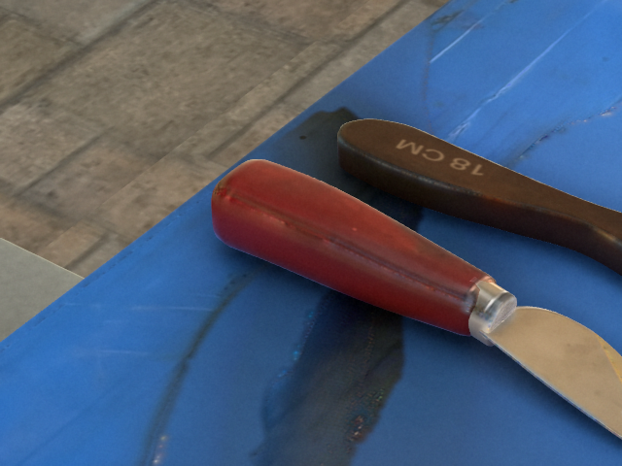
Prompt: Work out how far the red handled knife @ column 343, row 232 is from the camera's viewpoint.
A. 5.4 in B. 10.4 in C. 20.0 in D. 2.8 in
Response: C.

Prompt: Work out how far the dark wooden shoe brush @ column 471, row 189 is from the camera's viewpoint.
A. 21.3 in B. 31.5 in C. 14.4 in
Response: A.

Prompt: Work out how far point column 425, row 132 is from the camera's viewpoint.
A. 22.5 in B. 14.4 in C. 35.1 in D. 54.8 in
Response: A.

